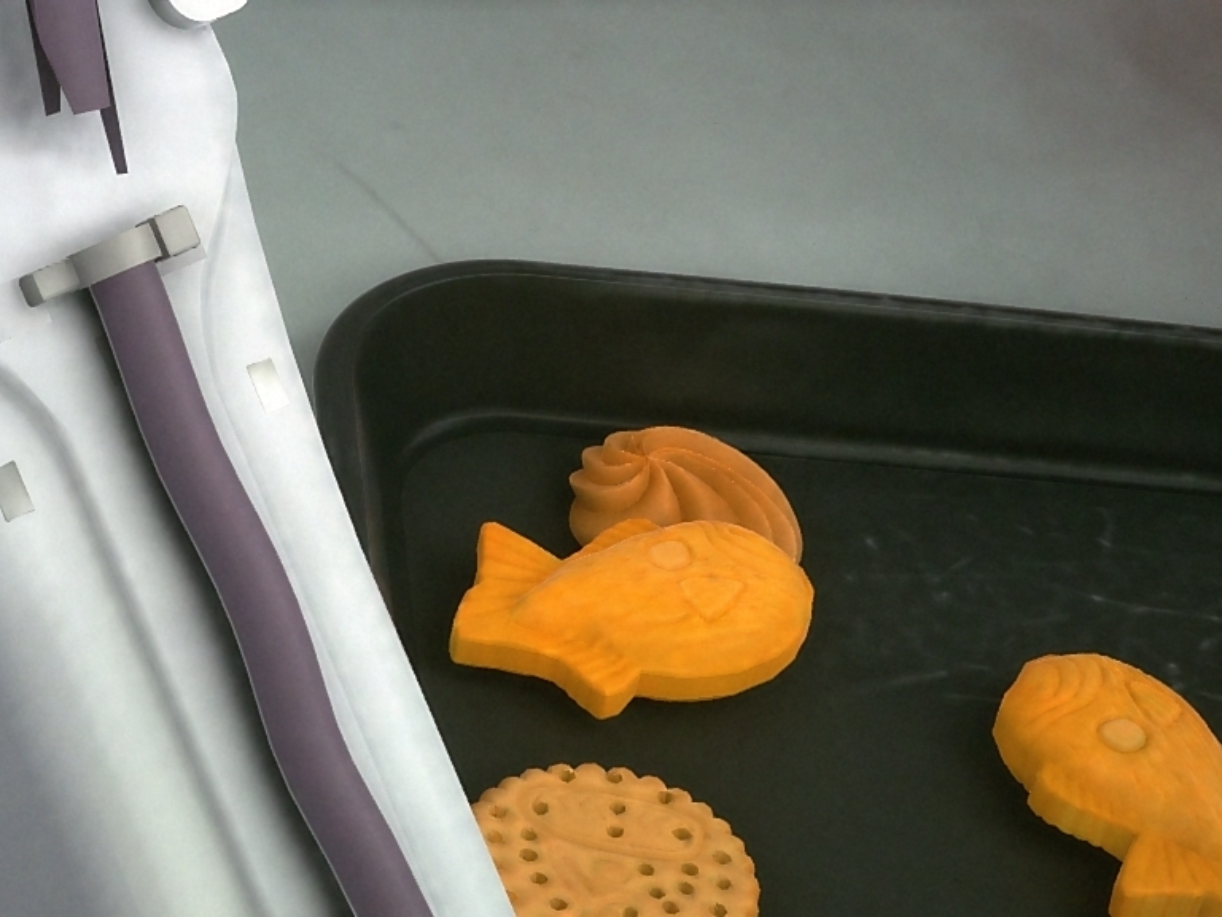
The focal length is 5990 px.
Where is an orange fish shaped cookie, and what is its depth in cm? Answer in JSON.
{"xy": [651, 613], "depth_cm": 97.0}
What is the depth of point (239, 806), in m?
0.581
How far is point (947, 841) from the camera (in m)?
0.969
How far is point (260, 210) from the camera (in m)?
1.071
